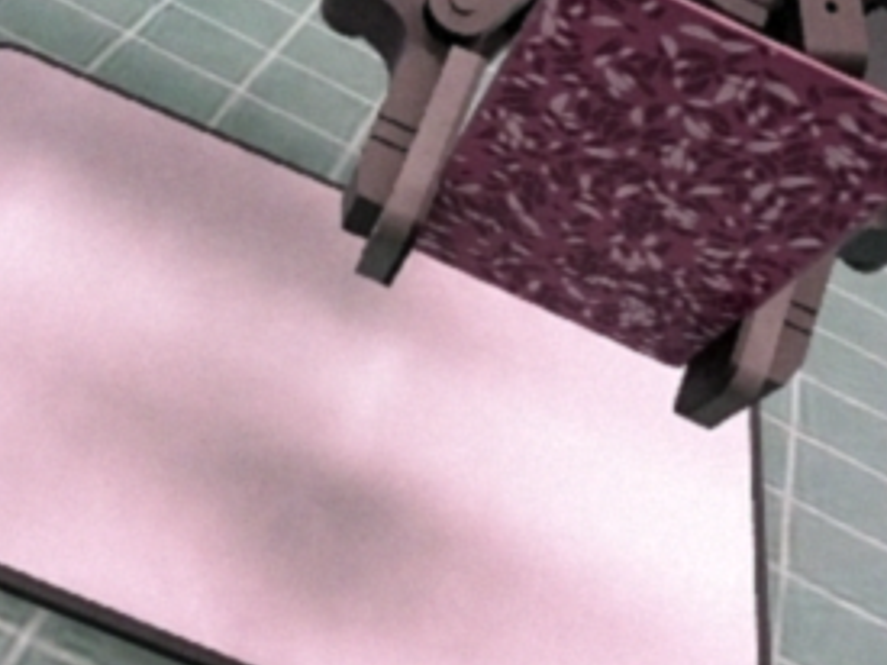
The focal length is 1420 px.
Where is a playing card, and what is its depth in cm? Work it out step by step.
Location: (698, 166)
Edges: (483, 92), (823, 254)
Apparent span = sqrt((823 - 483)^2 + (254 - 92)^2) = 377 px
True span: about 5.7 cm
Distance = focal length * true span / apparent span = 1420 * 5.7 / 377 = 21.5 cm
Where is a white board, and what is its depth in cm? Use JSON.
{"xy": [459, 582], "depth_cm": 38.7}
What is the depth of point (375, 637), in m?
0.363
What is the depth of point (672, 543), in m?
0.432
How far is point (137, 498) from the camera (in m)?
0.367
